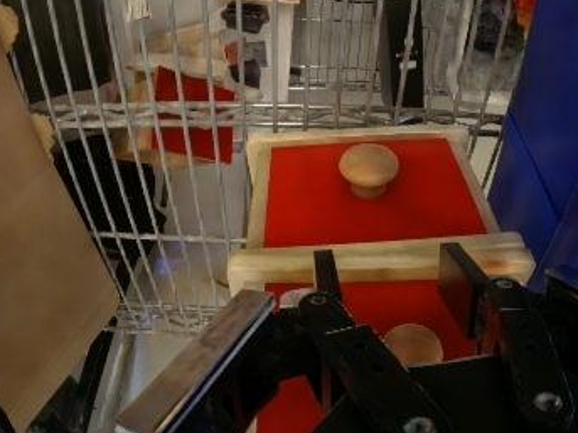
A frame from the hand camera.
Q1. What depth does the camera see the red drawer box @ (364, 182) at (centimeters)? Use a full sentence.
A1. The distance from the camera to the red drawer box @ (364, 182) is 21.9 cm.

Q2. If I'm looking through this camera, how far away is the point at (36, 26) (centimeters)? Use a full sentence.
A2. Measured from the camera, the point at (36, 26) is 54.9 cm away.

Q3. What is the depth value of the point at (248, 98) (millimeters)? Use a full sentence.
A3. In this image, the depth of the point at (248, 98) is roughly 622 mm.

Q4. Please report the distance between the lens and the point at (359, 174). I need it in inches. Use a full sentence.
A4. The depth of the point at (359, 174) is 8.6 in.

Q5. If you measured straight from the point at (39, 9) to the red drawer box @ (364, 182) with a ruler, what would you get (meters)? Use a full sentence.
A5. The distance of the point at (39, 9) from the red drawer box @ (364, 182) is about 0.600 m.

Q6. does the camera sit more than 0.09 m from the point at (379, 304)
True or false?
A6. true

